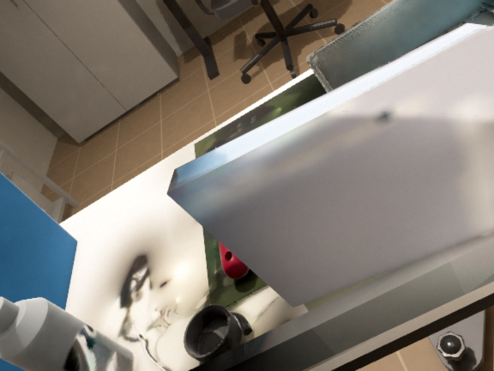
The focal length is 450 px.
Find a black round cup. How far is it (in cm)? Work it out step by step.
Location: (207, 330)
Endpoints: (184, 345), (235, 319)
Size in the image = √((235 − 184)² + (345 − 319)²) = 57 px
Actual size ≈ 5.7 cm
Distance = focal length × actual size ÷ size in the image = 450 × 5.7 ÷ 57 = 45.0 cm
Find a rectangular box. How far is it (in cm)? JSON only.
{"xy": [439, 124], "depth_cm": 23.7}
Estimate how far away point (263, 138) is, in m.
0.235
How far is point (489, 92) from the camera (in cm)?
22.5
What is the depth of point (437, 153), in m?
0.254
